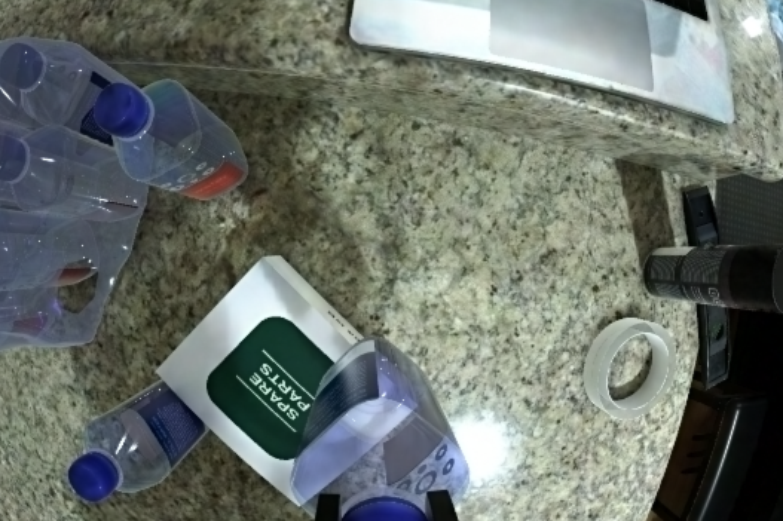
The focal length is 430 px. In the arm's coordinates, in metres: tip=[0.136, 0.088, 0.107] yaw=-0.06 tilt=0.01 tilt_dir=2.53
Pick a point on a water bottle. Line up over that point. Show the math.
Water bottle: pixel (187, 156)
Where the gripper would land: (376, 388)
Error right in the picture: about -0.120 m
Error up in the picture: about 0.150 m
Picture right, in the arm's axes = (cos(yaw), sin(yaw)) = (cos(-0.06), sin(-0.06)) = (0.998, -0.060)
Picture up, in the arm's axes = (-sin(yaw), cos(yaw)) = (0.060, 0.998)
Move = error right * picture right + error up * picture up = -0.120 * (0.998, -0.060) + 0.150 * (0.060, 0.998) = (-0.111, 0.157) m
Target = tip + move = (0.136, 0.088) + (-0.111, 0.157) = (0.025, 0.245) m
Length of the move = sqrt((-0.111)^2 + 0.157^2) = 0.192 m
Lined up to begin with (within 0.02 m)? 0.192 >= 0.02, so no
